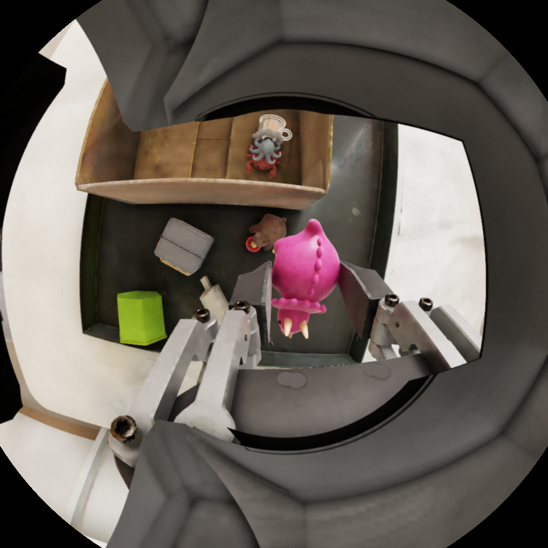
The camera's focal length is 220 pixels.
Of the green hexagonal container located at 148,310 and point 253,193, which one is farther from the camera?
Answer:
the green hexagonal container located at 148,310
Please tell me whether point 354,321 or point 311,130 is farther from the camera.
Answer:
point 311,130
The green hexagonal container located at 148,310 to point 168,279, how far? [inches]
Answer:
1.9 inches
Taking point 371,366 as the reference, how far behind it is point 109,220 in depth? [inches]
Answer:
6.1 inches
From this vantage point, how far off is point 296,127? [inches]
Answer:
8.3 inches
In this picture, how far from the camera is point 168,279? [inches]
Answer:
8.8 inches
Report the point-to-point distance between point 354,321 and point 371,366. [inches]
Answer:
2.0 inches
